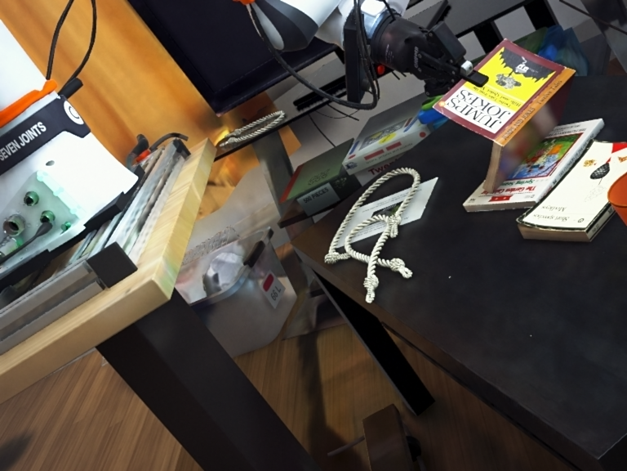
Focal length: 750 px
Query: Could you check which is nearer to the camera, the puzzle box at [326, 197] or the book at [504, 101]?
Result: book
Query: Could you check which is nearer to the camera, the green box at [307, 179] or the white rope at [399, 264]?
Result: white rope
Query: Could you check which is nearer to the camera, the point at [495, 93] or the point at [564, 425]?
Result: point at [564, 425]
